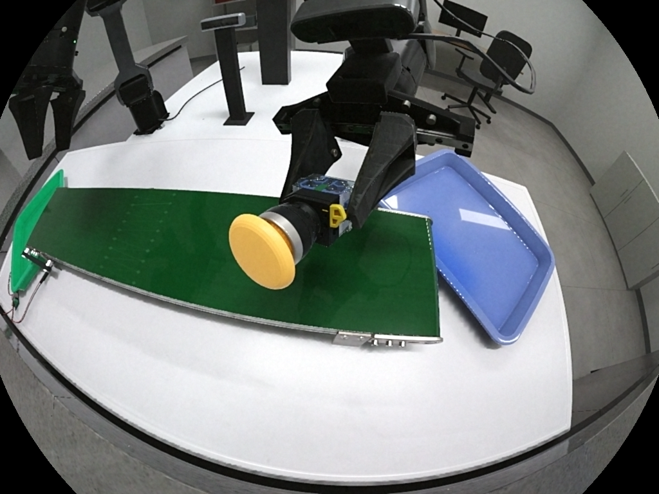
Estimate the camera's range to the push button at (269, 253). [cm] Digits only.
9.3
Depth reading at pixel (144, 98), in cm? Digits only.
39.3
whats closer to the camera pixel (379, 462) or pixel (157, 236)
pixel (379, 462)
